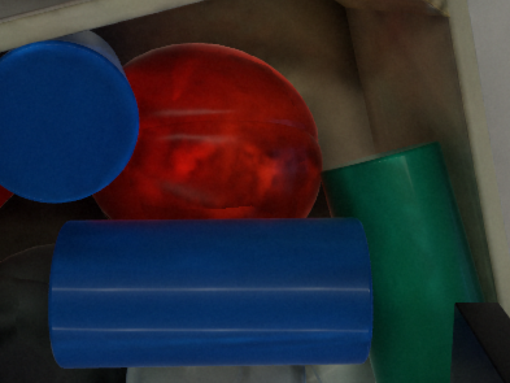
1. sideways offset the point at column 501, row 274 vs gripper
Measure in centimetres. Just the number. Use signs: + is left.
-6.0
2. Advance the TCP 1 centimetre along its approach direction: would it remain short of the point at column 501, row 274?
yes
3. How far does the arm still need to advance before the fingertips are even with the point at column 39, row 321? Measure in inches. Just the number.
0.9
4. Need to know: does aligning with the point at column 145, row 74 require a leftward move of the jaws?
yes
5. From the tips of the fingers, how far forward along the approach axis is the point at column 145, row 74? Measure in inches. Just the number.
1.2
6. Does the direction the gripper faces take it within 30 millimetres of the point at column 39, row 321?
no
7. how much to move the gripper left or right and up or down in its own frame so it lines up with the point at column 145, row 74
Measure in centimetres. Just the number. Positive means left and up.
[1.7, 4.4]
